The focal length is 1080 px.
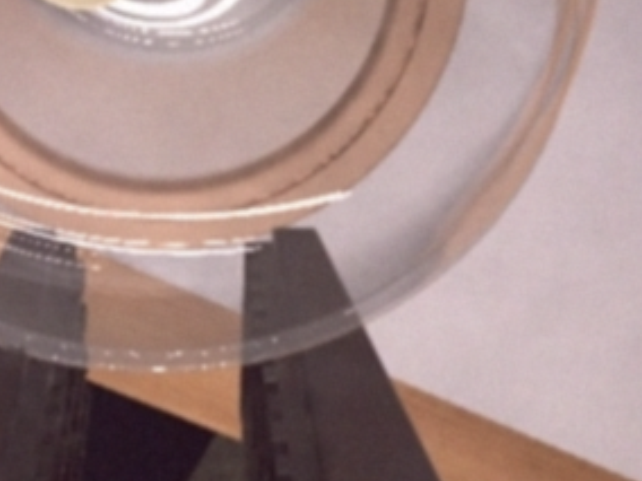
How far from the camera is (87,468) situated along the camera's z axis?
80.0 cm

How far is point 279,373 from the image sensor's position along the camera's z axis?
0.092 m

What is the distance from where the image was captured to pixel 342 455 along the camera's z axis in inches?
3.17

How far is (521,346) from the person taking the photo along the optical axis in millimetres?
284

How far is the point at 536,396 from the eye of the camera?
292 millimetres

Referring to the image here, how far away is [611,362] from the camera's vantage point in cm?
29.0

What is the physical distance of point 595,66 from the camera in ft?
0.828

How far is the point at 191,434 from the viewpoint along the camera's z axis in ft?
2.612

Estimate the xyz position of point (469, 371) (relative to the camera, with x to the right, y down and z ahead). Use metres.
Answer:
(0.037, 0.034, 0.286)

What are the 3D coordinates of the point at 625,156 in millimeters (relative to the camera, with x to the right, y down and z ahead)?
(70, -20, 263)

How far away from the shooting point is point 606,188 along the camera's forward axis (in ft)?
0.875
